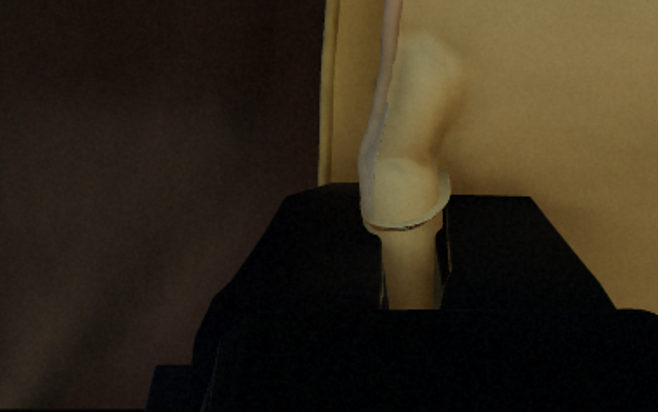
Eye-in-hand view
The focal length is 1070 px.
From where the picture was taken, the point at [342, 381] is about 2.3 inches away.
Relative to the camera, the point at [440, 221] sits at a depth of 4.7 inches.
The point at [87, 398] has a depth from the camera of 9.3 inches.
